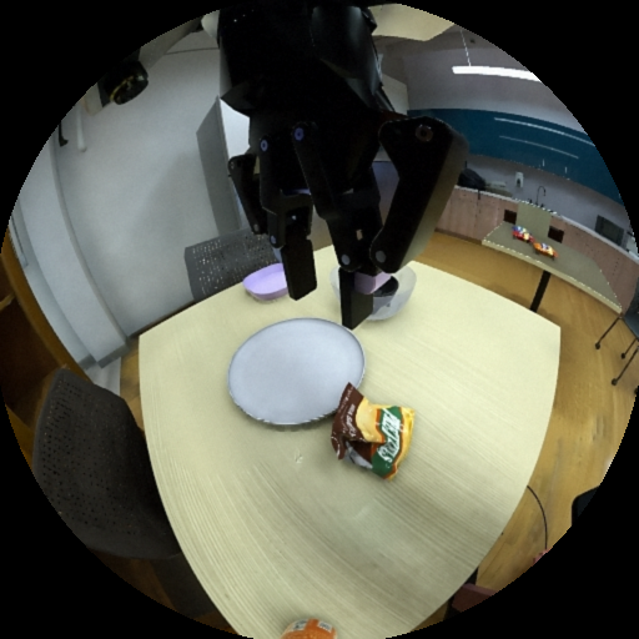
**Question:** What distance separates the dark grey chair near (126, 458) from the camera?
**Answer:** 331 millimeters.

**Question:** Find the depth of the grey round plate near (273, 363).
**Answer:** 424 millimeters.

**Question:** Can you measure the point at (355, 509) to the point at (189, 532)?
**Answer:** 239 millimeters.

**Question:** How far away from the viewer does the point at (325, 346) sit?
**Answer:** 449 millimeters.

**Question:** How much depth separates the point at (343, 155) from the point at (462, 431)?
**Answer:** 197 millimeters.

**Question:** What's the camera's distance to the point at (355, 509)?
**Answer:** 209 millimeters.

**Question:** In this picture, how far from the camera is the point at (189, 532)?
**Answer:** 174 millimeters.

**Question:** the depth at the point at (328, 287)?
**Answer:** 640 millimeters.

